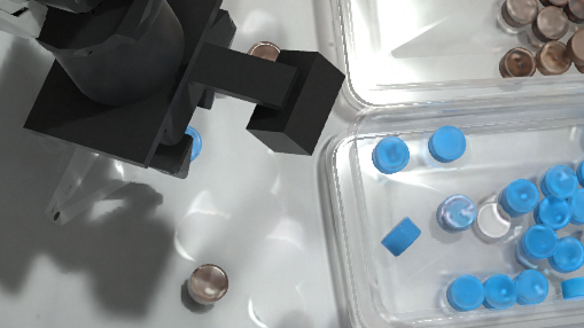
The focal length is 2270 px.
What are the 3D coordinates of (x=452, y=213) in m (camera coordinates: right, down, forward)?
(0.084, 0.026, 1.191)

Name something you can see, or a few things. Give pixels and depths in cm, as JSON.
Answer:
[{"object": "short blue cylinder", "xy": [551, 212], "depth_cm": 120.6}]

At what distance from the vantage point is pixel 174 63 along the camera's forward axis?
3.457 feet

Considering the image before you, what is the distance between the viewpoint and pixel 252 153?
1.19 metres

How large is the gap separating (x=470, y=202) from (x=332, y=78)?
7.20 inches

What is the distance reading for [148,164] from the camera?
104.8 centimetres

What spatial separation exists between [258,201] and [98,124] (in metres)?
0.15

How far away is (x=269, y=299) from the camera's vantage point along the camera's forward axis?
3.841ft

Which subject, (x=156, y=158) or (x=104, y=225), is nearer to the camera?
(x=156, y=158)

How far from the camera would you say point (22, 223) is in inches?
45.25

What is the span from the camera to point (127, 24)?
0.99 metres

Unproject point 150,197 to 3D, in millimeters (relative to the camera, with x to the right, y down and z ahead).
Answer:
(-73, 17, 1168)

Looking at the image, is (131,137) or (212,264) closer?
(131,137)

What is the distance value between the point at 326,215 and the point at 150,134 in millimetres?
168

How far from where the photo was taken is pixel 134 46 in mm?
1017

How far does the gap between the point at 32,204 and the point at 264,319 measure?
132 millimetres

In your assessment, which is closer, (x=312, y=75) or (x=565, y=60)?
(x=312, y=75)

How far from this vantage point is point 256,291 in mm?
1170
